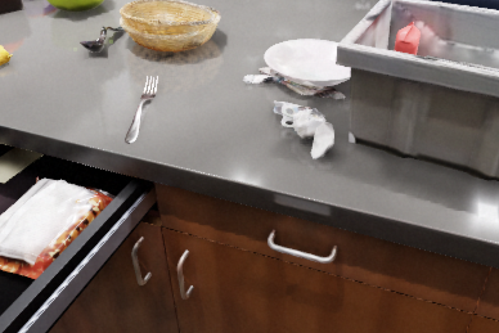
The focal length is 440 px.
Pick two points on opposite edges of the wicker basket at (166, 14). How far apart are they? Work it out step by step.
Physical size ≈ 20.1 cm
Edges: (122, 17), (214, 17)
Size in pixels = 214 - 122 = 92 px
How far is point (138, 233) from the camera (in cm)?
80.5
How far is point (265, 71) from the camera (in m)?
0.918
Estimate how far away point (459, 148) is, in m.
0.638
